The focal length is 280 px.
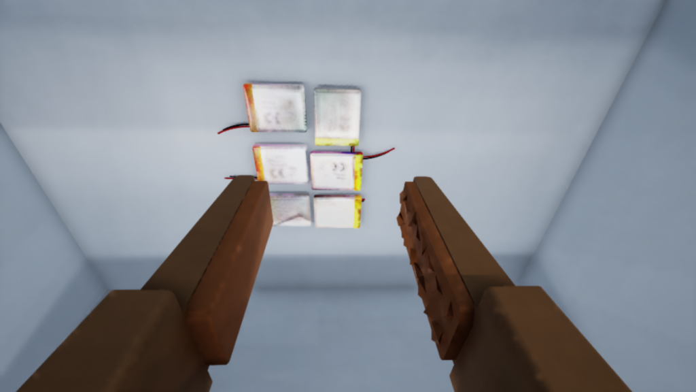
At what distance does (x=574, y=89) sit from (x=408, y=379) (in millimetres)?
169

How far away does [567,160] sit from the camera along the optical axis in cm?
15.5

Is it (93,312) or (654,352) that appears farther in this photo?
(654,352)

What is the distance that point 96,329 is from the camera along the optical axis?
28 mm

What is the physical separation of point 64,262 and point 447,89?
0.765ft

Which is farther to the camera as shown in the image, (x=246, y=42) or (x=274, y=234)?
(x=274, y=234)

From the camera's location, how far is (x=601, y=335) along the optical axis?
0.471ft

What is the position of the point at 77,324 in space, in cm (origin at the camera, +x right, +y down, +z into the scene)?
(-16.7, 7.9, 17.4)

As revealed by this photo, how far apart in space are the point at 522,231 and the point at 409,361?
107 millimetres

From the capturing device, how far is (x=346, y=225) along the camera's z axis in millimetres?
169

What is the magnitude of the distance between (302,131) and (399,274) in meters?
0.122

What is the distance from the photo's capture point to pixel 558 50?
125mm

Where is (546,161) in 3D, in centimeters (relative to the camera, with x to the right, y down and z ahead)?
(10.9, -1.9, 15.5)

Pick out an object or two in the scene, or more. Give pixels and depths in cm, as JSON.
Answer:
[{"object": "white battery", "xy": [325, 169], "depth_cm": 14.8}]

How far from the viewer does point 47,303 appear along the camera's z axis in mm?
156

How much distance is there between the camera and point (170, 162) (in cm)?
14.8

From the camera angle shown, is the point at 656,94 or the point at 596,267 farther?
the point at 596,267

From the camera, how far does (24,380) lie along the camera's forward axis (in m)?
0.145
